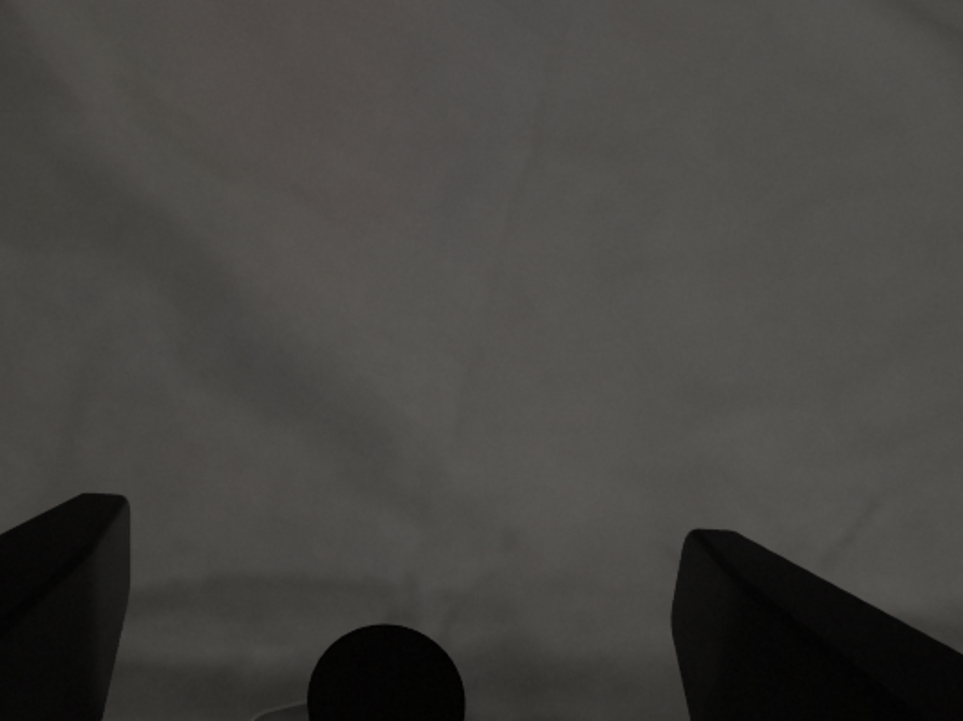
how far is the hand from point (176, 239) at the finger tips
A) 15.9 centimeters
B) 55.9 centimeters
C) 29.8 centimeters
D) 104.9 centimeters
A
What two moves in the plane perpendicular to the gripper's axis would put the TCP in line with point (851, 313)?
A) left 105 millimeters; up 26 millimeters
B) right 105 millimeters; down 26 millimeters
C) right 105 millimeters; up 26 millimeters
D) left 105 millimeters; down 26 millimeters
B
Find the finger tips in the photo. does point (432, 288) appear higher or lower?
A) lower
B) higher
B
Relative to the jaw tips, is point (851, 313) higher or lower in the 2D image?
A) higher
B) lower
A
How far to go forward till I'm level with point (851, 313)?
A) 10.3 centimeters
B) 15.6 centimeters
B
